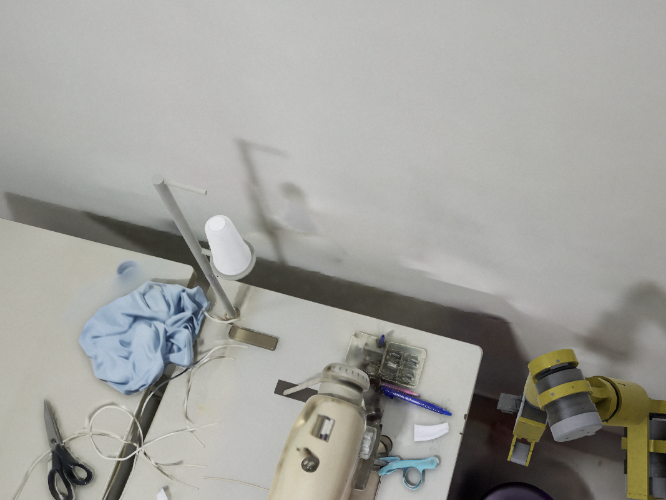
Query: From where this photo was taken, how far away is the black-handled scissors located at column 57, row 461 (meters)? Leave out the unit.
Result: 1.51
Query: What's the camera's distance to point column 36, row 89 (meters)? Leave out the unit.
Result: 1.48
Query: What's the depth of the light blue thread snips located at column 378, row 462 in this frame (meters)? Leave out the unit.
Result: 1.46
Query: Okay, the light blue crumpled cloth located at column 140, row 324 versus the white cone located at column 225, row 234: which one's closer to the camera?
Result: white cone
Query: Answer this for the image: point column 645, row 410 closer to the camera than the grey thread stand pole located at column 196, row 250? True or false?
Result: True
Query: Looking at this photo, what's the depth of point column 80, row 85 (meters)? Leave out the unit.
Result: 1.41
Query: How far away does point column 190, row 413 sit from the point where this was shot (meters)? Leave out the unit.
Result: 1.54
Query: Range to point column 561, row 151 (meters)? Leave out the unit.
Result: 1.14
